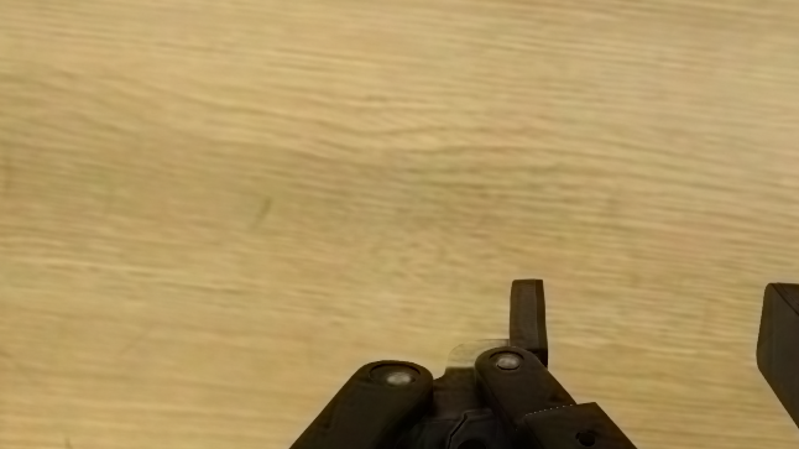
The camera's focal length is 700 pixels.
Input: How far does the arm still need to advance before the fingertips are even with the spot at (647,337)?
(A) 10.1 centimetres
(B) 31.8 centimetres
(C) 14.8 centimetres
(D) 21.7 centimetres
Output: A
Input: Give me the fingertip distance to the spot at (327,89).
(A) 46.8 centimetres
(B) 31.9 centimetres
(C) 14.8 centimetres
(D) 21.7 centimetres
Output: C
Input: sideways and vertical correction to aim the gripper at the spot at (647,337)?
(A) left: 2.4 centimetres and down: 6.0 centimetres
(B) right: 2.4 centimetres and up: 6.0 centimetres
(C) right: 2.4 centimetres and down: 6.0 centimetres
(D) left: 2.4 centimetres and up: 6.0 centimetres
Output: C
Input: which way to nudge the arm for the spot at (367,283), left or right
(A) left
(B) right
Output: A
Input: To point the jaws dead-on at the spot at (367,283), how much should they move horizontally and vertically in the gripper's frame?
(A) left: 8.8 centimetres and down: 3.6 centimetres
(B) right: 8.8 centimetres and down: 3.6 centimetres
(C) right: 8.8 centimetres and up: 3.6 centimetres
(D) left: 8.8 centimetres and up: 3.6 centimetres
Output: A
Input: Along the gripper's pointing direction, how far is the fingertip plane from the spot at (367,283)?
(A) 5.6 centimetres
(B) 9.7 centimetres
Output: B
